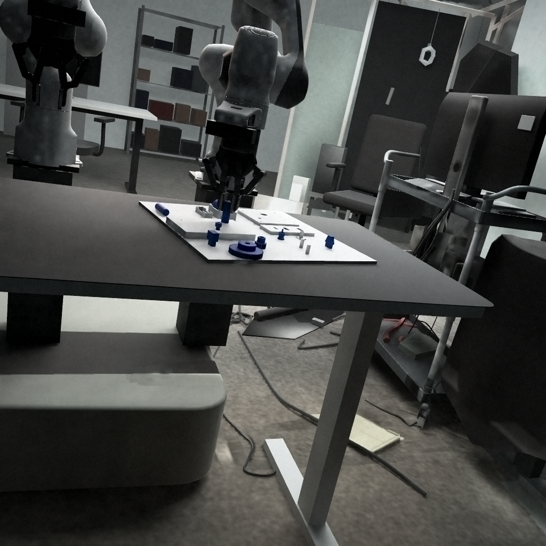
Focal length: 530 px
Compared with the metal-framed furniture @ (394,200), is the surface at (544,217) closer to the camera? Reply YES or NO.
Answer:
YES
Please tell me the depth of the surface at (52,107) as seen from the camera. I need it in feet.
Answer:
It's 4.4 feet away.
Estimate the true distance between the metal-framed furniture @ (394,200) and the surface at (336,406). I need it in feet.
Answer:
I'd say 4.5 feet.
